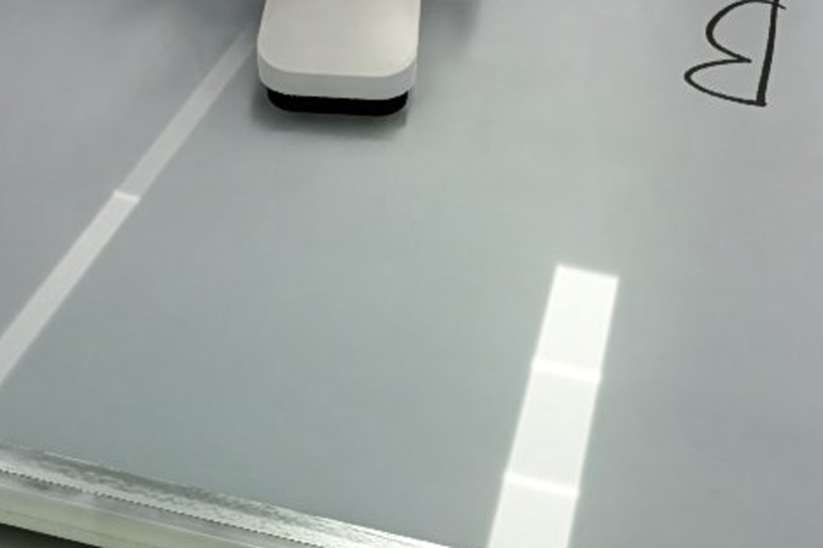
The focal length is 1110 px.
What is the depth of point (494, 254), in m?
0.375
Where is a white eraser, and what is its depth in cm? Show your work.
Pixel: (330, 39)
Edges: (264, 4), (419, 16)
Apparent span = √((419 - 264)² + (16 - 4)²) = 155 px
Real span ≈ 6.0 cm
Distance from the camera = focal length × real span / apparent span = 1110 × 6.0 / 155 = 43.0 cm
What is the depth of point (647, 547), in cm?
29.6
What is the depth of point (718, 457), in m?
0.320
